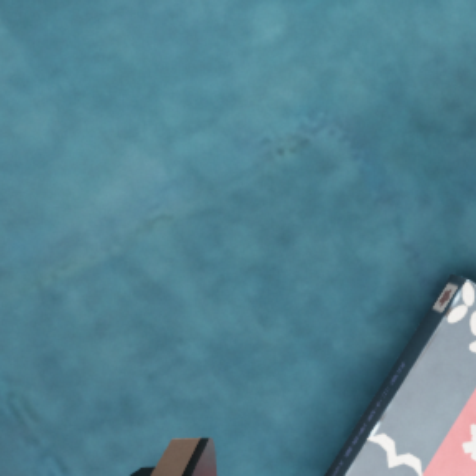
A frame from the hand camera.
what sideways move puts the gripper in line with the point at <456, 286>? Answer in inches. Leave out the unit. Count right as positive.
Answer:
+1.6
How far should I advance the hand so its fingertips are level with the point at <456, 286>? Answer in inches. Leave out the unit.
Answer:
7.8
